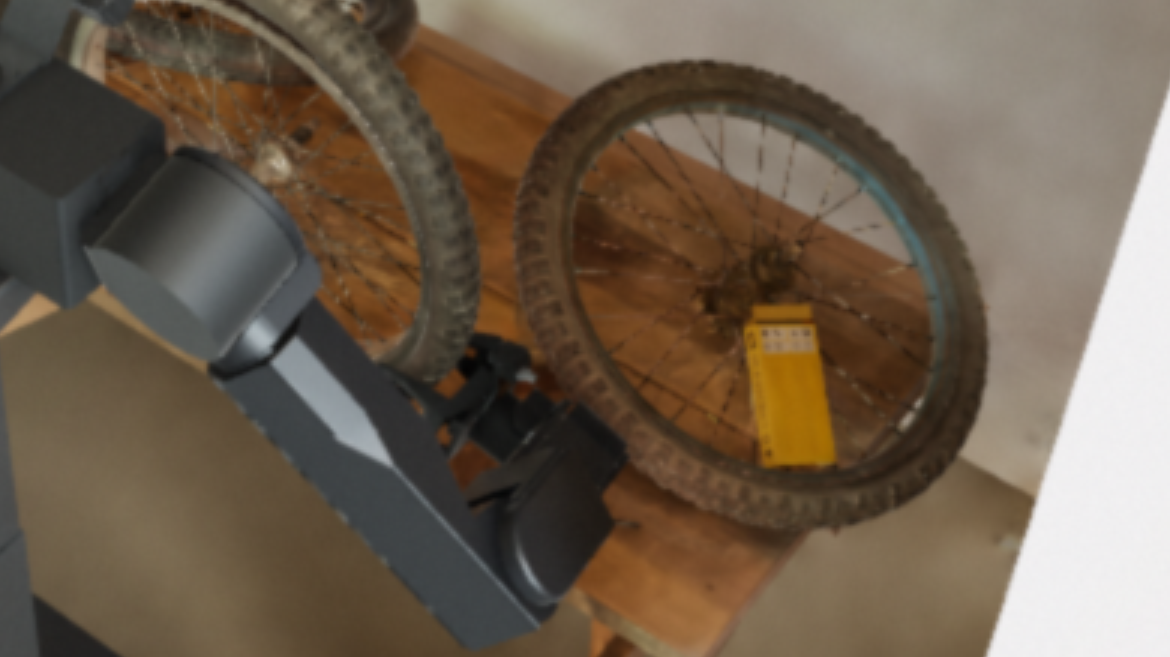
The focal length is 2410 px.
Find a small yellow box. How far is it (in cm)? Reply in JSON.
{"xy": [778, 331], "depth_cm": 223.8}
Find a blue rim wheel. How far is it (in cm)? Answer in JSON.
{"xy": [640, 91], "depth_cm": 235.1}
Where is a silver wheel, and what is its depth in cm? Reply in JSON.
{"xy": [286, 163], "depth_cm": 218.7}
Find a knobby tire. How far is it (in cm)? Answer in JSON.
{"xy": [334, 31], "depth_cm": 197.6}
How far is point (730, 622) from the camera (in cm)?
216.1
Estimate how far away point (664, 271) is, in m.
2.446
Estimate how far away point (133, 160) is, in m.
1.718
